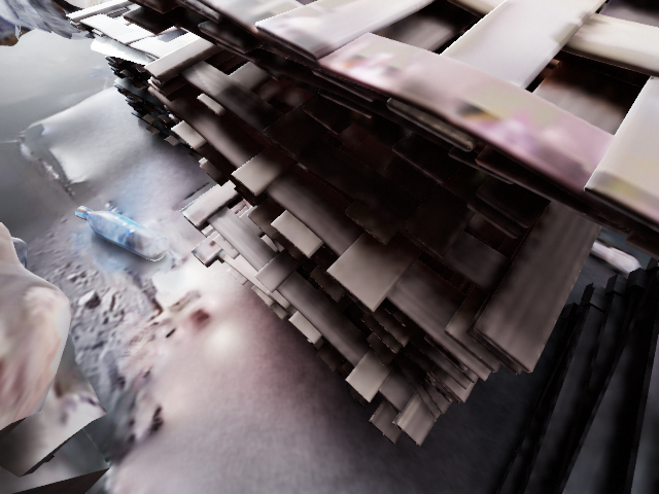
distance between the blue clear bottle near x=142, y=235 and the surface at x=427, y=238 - 18.2in
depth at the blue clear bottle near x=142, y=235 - 18.9in
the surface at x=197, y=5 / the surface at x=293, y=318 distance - 9.3in
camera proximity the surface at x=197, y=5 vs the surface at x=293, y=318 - the surface at x=197, y=5
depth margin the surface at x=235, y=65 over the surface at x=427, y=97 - 7.2in
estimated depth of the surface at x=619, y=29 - 5.0in
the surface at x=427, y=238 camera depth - 6.8in
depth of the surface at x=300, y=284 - 12.2in
